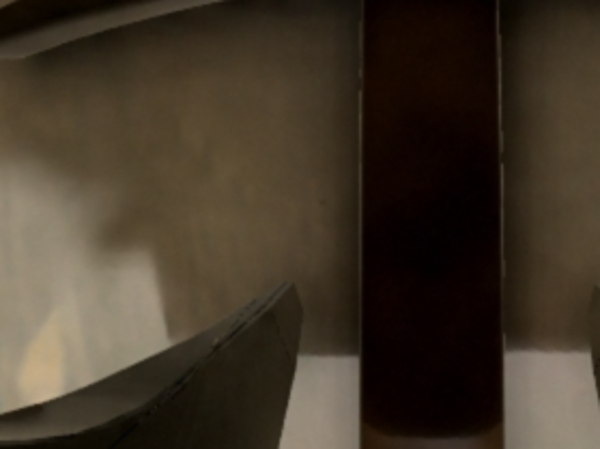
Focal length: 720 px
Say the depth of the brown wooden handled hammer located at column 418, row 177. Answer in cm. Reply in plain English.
The distance from the camera to the brown wooden handled hammer located at column 418, row 177 is 14.1cm.
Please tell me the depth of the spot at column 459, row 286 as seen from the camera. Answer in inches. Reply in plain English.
Relative to the camera, the spot at column 459, row 286 sits at a depth of 5.6in.
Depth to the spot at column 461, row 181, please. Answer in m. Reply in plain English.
The spot at column 461, row 181 sits 0.139m from the camera.
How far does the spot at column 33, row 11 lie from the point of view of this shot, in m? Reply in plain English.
In this image, the depth of the spot at column 33, row 11 is roughly 0.144m.
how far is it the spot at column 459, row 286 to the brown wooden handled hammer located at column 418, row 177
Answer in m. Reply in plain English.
The straight-line distance between the spot at column 459, row 286 and the brown wooden handled hammer located at column 418, row 177 is 0.024m.
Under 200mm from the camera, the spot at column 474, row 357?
yes
